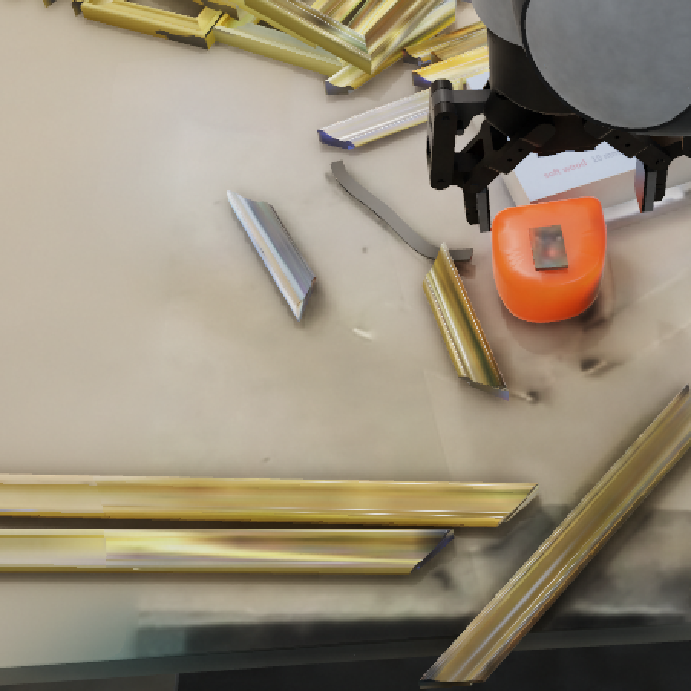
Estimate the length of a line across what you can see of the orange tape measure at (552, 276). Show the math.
Real size ≈ 7.4 cm
Opposite edges: (542, 202), (559, 319)
Size in pixels = √((559 - 542)² + (319 - 202)²) = 118 px
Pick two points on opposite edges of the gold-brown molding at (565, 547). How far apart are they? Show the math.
Real size ≈ 2.4 cm
Opposite edges: (551, 534), (585, 565)
Size in pixels = √((585 - 551)² + (565 - 534)²) = 46 px
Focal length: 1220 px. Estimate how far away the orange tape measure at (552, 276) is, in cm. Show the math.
Distance = focal length · real size / size in pixels = 1220 · 7.4 / 118 = 76.5 cm
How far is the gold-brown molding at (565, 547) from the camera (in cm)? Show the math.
Distance = focal length · real size / size in pixels = 1220 · 2.4 / 46 = 63.7 cm
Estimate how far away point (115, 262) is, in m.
0.813
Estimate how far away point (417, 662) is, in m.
1.127
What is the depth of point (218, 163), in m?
0.855
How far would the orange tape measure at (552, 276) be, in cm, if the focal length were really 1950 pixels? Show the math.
Distance = focal length · real size / size in pixels = 1950 · 7.4 / 118 = 122.3 cm
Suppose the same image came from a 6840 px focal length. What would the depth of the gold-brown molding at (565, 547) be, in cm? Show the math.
Distance = focal length · real size / size in pixels = 6840 · 2.4 / 46 = 356.9 cm
